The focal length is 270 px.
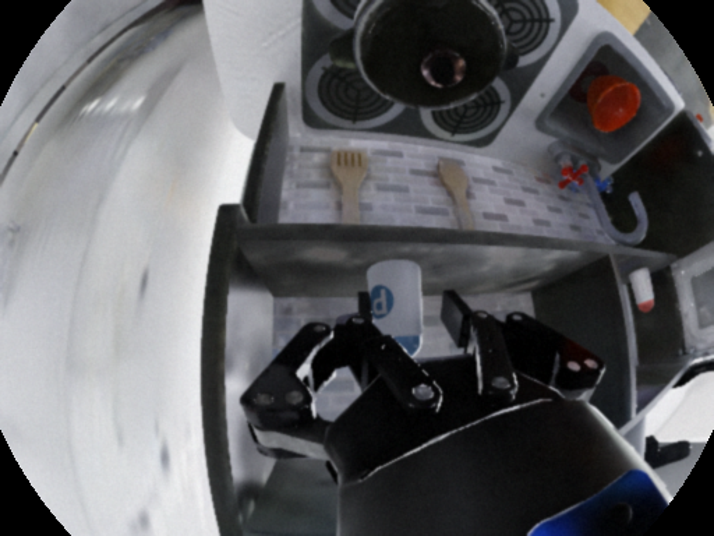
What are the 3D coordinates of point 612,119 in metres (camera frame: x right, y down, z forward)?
(0.429, -0.249, 0.255)

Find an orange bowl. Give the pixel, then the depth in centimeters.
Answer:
(612, 102), 24.0 centimeters

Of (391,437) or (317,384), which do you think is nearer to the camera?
(391,437)

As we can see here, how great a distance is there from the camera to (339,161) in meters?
0.295

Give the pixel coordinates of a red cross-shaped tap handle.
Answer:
(568, 172)

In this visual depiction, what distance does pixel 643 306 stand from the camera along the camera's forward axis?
21.7cm

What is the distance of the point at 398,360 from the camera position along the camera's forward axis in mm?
88

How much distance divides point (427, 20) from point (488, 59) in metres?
0.058

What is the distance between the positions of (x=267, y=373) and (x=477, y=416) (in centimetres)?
6.9

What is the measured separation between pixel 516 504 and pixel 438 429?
4.3 cm

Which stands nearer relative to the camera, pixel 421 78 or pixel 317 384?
pixel 317 384

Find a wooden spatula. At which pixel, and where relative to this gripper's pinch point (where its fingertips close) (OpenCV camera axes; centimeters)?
(350, 169), offset (-3.8, -13.5, 12.1)

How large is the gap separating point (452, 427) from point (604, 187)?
0.474 m

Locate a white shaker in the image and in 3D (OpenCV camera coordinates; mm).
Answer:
[644, 292], at (394, 33, 216)

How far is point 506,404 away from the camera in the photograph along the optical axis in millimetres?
66

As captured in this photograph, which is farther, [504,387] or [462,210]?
[462,210]

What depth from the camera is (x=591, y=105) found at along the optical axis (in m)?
0.238

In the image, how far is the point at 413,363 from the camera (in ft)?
0.273

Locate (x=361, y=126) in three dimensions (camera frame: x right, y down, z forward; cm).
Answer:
(0.6, -17.5, 30.3)

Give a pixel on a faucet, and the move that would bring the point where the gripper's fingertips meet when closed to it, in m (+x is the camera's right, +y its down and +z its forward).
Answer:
[639, 231], offset (0.368, -0.075, 0.056)

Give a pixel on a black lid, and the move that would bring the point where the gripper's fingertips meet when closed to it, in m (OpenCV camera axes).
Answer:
(421,52), offset (0.014, -0.174, -0.029)

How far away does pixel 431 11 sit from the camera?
11.3 cm

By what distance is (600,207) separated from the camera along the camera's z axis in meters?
0.273
